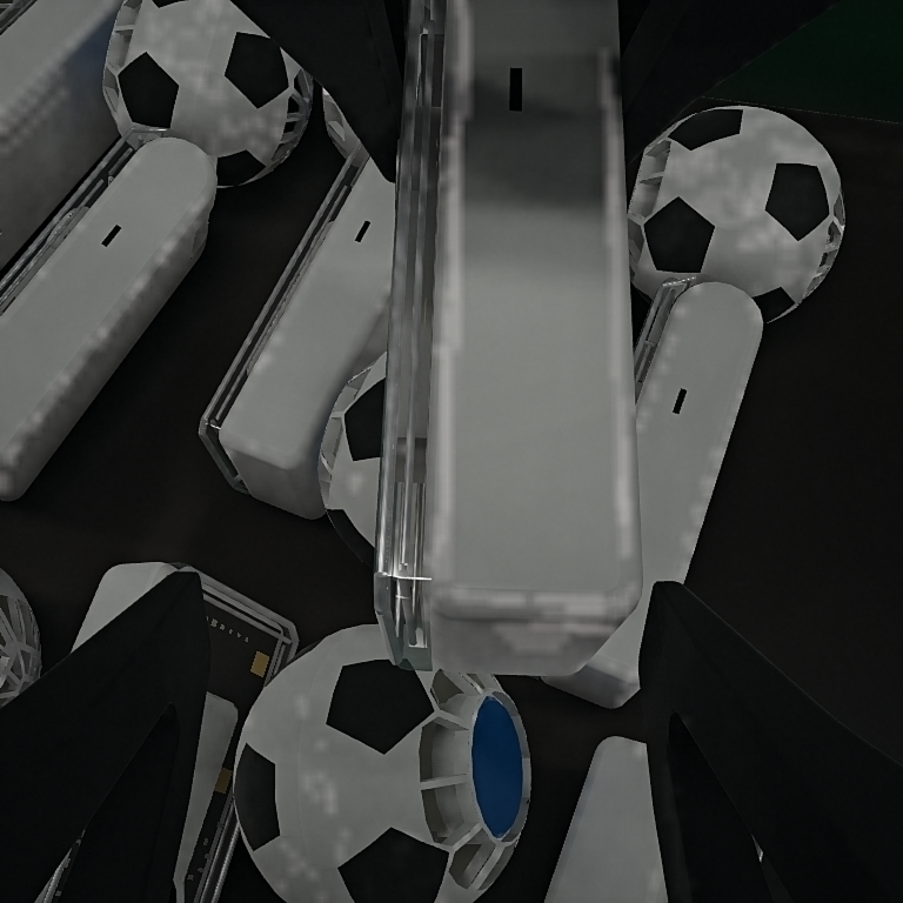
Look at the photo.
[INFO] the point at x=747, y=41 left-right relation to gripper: right
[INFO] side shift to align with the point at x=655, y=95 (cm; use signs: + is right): +3
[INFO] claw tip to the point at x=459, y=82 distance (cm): 7
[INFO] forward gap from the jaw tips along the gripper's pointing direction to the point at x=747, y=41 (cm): 3
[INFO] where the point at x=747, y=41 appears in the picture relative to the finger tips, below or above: above
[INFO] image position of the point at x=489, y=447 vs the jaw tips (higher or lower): higher
